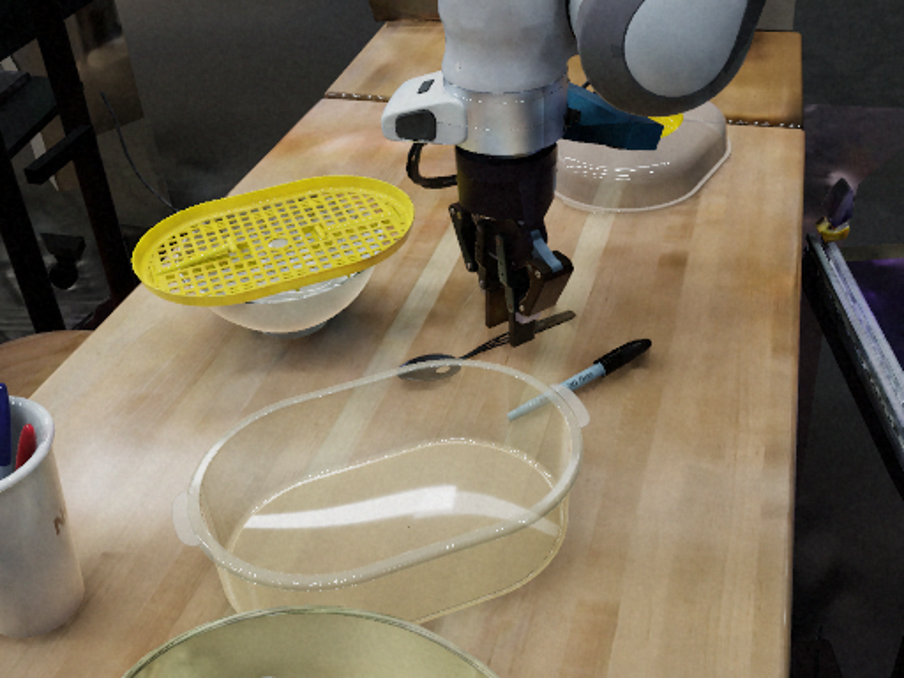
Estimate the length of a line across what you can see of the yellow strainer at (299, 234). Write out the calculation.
Real size ≈ 23.7 cm
Opposite edges: (136, 274), (414, 207)
Apparent size = √((414 - 136)² + (274 - 207)²) = 286 px
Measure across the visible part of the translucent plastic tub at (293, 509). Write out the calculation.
Real size ≈ 23.8 cm
Opposite edges: (205, 552), (584, 446)
Apparent size = √((584 - 205)² + (552 - 446)²) = 394 px
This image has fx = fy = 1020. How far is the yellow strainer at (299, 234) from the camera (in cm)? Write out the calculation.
Distance from the camera = focal length · real size / apparent size = 1020 · 23.7 / 286 = 84.5 cm
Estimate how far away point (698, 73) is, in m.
0.59
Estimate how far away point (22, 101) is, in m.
2.18
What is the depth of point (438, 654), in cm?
53.3
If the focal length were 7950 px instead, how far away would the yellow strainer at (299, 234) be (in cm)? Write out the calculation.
Distance from the camera = focal length · real size / apparent size = 7950 · 23.7 / 286 = 658.8 cm
